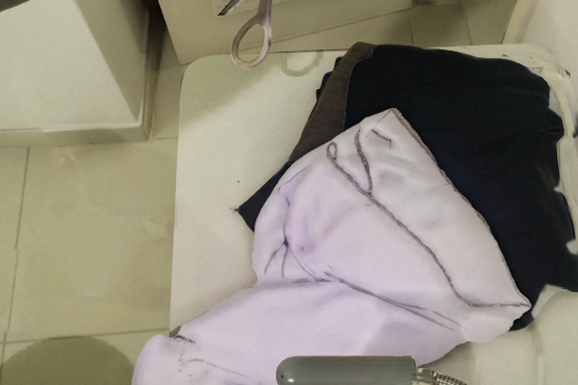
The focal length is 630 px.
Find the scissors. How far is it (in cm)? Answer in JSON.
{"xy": [263, 8], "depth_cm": 65.8}
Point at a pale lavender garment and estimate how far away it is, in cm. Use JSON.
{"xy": [437, 284], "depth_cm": 65.6}
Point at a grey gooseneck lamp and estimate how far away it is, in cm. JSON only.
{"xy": [407, 374], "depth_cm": 40.5}
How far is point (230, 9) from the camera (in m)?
0.674
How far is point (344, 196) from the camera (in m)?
0.674
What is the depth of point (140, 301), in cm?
150.5
